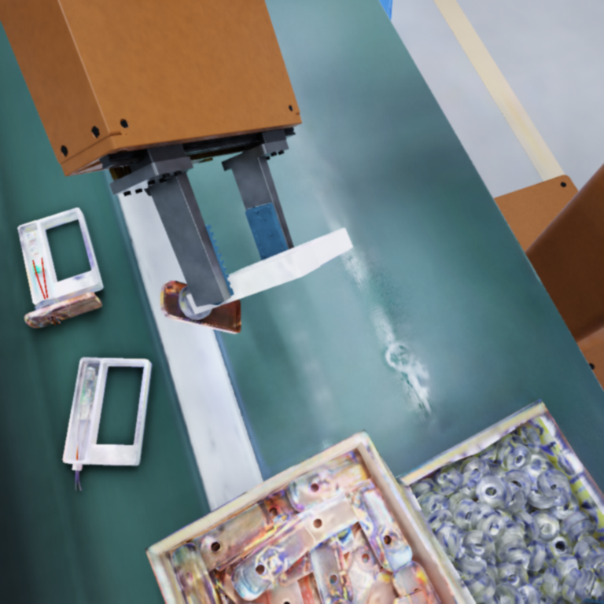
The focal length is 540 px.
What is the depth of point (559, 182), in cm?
111.0
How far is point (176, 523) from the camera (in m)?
0.425
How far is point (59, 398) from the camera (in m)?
0.459
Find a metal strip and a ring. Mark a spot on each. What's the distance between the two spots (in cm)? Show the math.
Metal strip: pixel (261, 524), depth ~ 37.4 cm
Ring: pixel (507, 462), depth ~ 40.5 cm
Gap across the image ~ 18.6 cm
Depth gap = 40.5 - 37.4 = 3.1 cm
Straight-line distance = sqrt(gap across the image**2 + depth gap**2) = sqrt(18.6**2 + 3.1**2) = 18.9 cm
